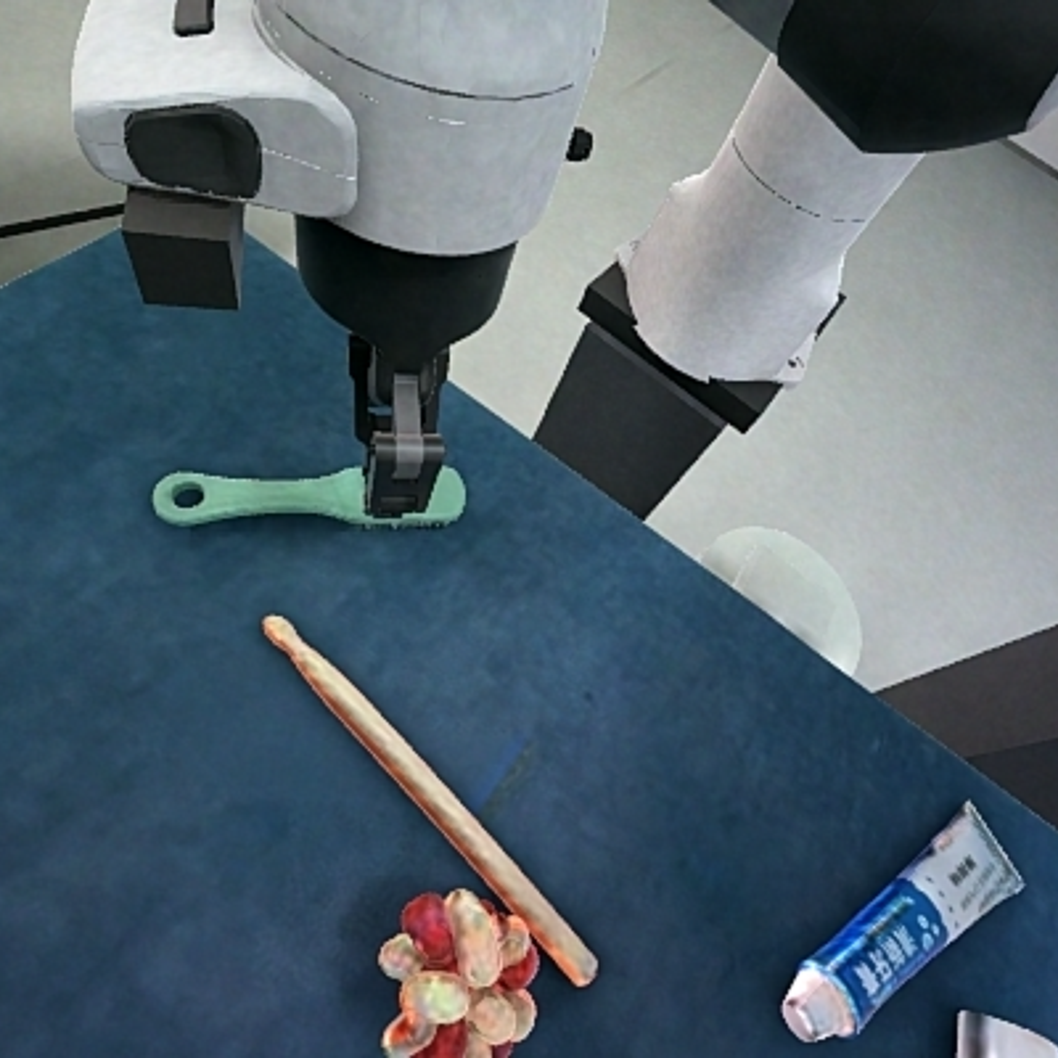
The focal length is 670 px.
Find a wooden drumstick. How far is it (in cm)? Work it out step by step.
Pixel: (427, 781)
Endpoints: (271, 616), (593, 978)
Size in the image = √((593 − 271)² + (978 − 616)²) = 484 px
True size ≈ 23.7 cm
Distance from the camera = focal length × true size ÷ size in the image = 670 × 23.7 ÷ 484 = 32.8 cm
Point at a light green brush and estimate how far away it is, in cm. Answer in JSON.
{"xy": [316, 493], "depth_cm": 38.5}
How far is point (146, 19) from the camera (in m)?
0.166
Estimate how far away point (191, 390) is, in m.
0.419
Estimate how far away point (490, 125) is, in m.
0.161
